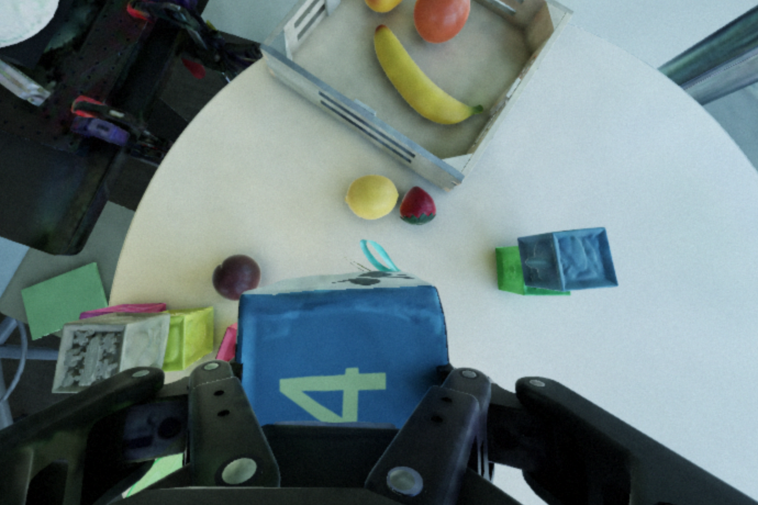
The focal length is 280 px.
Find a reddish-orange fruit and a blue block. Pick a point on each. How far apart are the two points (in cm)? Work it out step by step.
Reddish-orange fruit: at (448, 4), depth: about 34.6 cm
Blue block: at (569, 255), depth: about 26.3 cm
Offset in the image plane: about 30.8 cm
Depth offset = 34.6 - 26.3 = 8.3 cm
Total distance = sqrt(offset in the image plane^2 + depth offset^2) = sqrt(30.8^2 + 8.3^2) = 31.9 cm
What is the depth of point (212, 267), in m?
0.358
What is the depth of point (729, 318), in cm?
36.4
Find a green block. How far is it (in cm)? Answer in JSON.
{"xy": [509, 282], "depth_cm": 34.3}
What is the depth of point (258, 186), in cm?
37.6
